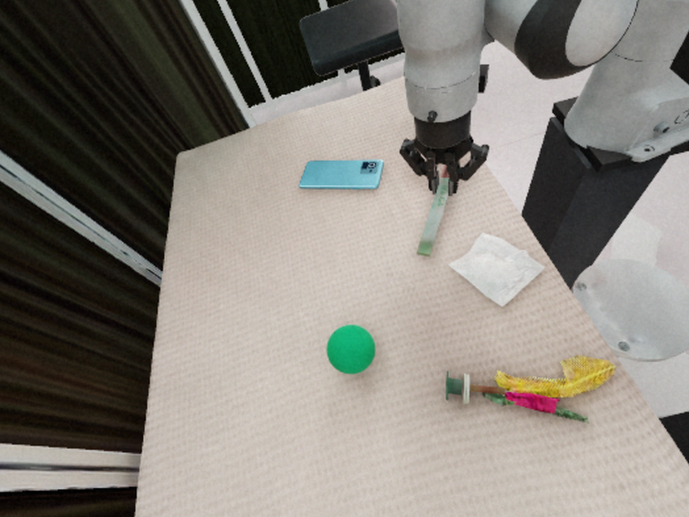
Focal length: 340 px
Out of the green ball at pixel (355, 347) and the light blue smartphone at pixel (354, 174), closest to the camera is the green ball.
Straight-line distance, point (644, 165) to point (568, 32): 16.8 inches.
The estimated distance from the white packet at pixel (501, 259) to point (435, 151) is 7.3 inches.
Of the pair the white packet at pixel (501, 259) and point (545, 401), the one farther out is the white packet at pixel (501, 259).
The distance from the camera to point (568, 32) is 10.9 inches.
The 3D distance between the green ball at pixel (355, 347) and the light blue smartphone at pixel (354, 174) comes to 14.2 inches.
